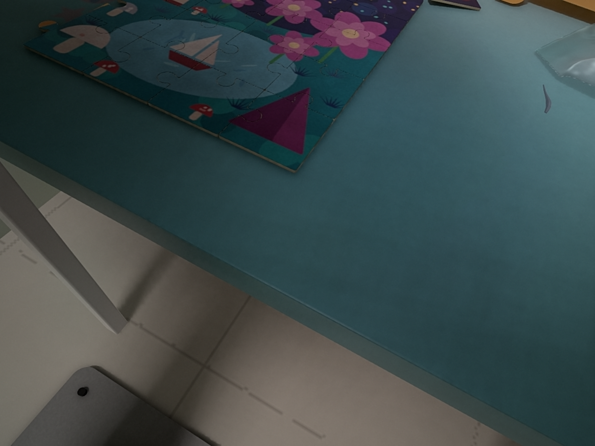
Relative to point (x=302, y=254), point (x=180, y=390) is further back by 63 cm.
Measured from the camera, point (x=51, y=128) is 17 cm away.
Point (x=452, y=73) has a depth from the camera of 24 cm.
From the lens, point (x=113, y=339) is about 82 cm away.
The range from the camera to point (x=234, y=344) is 85 cm.
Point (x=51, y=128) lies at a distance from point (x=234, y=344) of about 75 cm.
